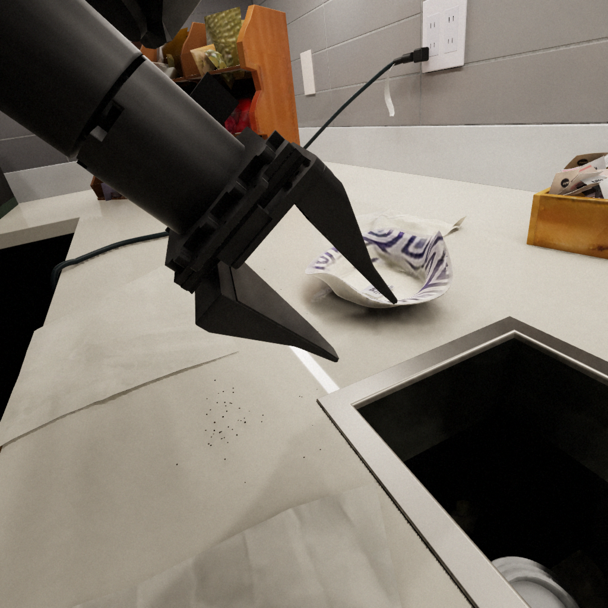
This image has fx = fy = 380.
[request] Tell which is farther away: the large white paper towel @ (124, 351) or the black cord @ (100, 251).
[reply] black cord
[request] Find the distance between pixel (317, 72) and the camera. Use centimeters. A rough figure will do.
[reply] 117
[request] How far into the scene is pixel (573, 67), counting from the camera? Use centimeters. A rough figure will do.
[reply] 55
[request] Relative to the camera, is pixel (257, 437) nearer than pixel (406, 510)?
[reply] No.
